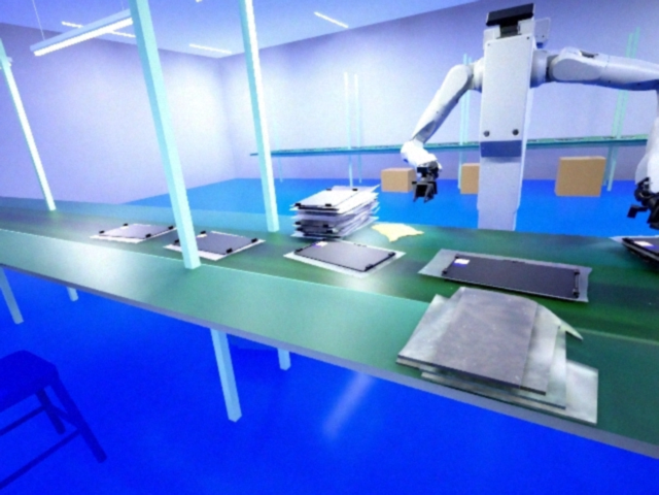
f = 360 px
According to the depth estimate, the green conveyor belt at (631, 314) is 31.9 inches from the camera.
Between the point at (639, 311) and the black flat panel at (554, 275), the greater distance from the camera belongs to the black flat panel at (554, 275).
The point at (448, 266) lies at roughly 43.5 inches from the camera.
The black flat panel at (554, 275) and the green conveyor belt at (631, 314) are 8.2 inches apart.
